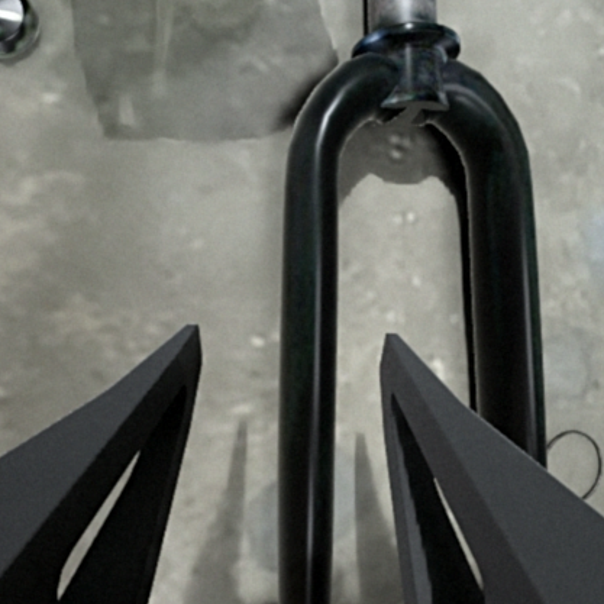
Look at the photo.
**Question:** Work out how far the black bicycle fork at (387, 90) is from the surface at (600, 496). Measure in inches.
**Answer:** Close to 9.4 inches.

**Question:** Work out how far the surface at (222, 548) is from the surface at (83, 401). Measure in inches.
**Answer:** Close to 3.5 inches.

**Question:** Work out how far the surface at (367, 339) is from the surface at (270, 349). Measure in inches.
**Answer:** Close to 1.8 inches.

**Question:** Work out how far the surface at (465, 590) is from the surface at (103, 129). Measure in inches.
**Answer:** Close to 7.6 inches.

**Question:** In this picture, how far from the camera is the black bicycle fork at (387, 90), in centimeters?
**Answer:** It's about 15.7 centimeters away.

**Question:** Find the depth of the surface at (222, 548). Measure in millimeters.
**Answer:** 203 millimeters or so.

